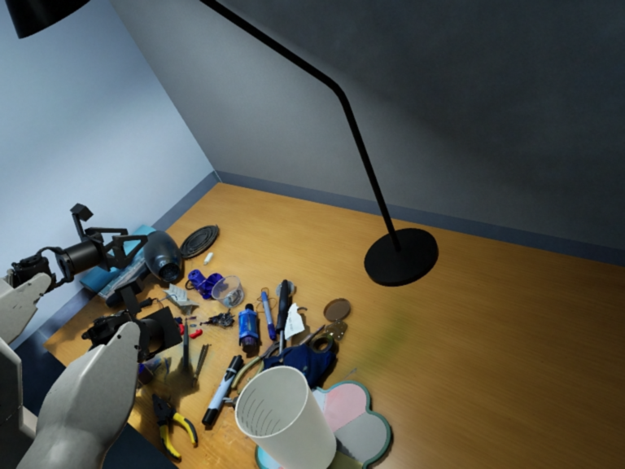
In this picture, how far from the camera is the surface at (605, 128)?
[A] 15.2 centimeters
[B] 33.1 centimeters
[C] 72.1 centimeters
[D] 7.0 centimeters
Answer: C
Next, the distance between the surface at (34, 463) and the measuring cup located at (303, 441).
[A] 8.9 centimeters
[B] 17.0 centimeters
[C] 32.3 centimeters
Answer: C
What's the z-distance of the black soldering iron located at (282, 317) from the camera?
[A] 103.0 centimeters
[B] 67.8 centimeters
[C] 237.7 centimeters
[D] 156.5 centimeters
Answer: A
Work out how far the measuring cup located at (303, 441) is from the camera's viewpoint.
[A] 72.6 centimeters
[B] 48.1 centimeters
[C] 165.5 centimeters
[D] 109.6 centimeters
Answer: A
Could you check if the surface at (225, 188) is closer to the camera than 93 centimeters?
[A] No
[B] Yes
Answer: A
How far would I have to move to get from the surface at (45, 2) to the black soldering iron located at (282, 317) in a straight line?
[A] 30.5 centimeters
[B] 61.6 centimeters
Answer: B
